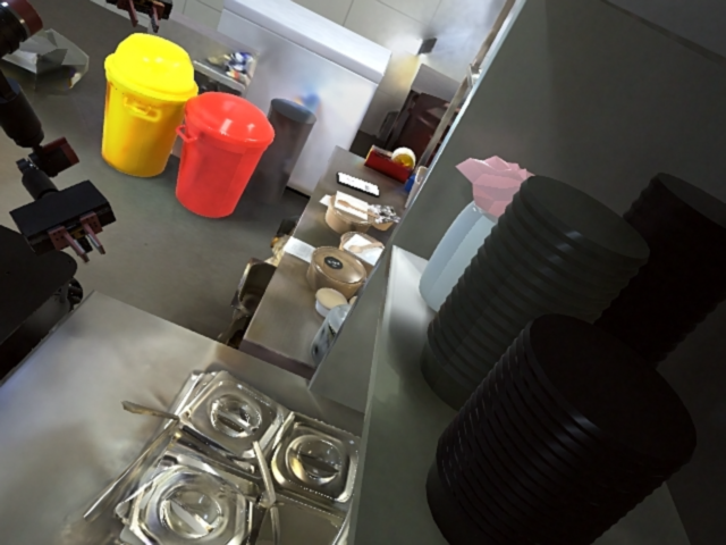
The camera is separated from the yellow bin @ [135, 105] by 266.1 cm.
The range from the camera to the spot at pixel [313, 419] is 106.1 cm.
Seen from the camera, the lid @ [186, 504] lies at a depth of 85.8 cm.
Out of the spot at pixel [702, 299] and the spot at pixel [40, 266], closest to the camera is the spot at pixel [702, 299].
The camera is separated from the spot at pixel [234, 335] by 148.4 cm.
